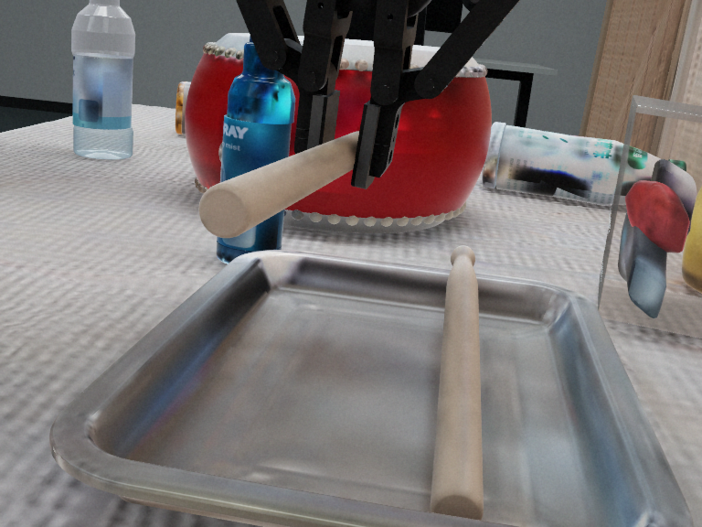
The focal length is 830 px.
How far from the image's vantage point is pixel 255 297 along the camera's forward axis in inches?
16.49

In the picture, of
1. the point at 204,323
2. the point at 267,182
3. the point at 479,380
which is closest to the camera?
the point at 267,182

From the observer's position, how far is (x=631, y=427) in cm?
28.6

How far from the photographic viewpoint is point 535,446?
30.5cm

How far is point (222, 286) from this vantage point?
38.8 centimetres

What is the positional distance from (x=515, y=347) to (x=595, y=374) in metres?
0.071

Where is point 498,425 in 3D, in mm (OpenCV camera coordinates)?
(56, 62, 318)

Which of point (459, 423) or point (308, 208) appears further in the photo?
point (308, 208)

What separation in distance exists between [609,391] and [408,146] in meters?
0.284

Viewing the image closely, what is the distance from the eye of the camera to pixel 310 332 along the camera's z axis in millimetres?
394

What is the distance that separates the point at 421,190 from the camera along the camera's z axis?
583 mm

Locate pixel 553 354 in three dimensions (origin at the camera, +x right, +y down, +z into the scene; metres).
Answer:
(0.096, 0.043, 0.395)

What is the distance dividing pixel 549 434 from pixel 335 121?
16.5 cm

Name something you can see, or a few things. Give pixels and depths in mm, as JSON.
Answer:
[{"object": "clear water bottle", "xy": [94, 29], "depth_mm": 732}, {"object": "wooden drumstick", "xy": [224, 218], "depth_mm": 231}]

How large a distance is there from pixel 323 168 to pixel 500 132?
0.518 metres

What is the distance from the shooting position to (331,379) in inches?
13.60

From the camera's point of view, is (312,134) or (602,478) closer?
(602,478)

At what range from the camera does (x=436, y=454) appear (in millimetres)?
265
